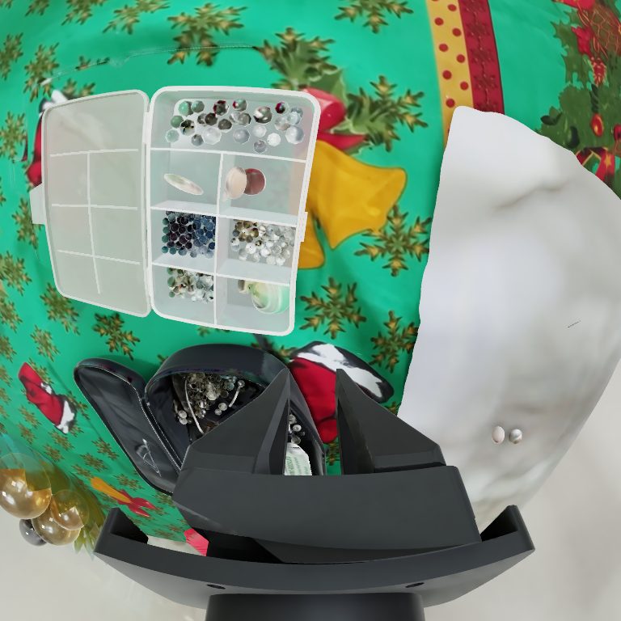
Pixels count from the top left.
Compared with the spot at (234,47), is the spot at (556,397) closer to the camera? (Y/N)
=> N
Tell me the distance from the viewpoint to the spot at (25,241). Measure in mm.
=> Somewhere near 182 millimeters.
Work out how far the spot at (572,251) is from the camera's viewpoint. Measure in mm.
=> 177 millimeters from the camera.
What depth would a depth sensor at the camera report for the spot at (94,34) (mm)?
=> Its depth is about 114 millimeters.
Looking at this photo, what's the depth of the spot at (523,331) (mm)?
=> 212 millimeters from the camera.
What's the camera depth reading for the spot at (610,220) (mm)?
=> I'd say 161 millimeters.
